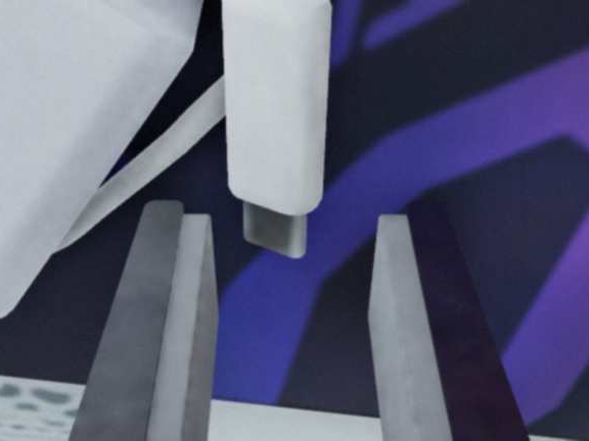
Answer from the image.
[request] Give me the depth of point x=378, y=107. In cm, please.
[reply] 10.9 cm.
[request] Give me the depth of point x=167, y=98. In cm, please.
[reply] 10.7 cm.
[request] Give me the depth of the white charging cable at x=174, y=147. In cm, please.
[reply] 9.4 cm.
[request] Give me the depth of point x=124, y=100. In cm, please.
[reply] 7.7 cm.
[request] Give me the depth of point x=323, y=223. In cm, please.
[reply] 12.3 cm.
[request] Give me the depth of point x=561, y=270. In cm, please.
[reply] 13.1 cm.
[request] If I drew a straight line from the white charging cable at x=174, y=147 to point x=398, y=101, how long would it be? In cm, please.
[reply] 3.5 cm.
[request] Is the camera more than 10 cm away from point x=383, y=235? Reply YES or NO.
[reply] NO.
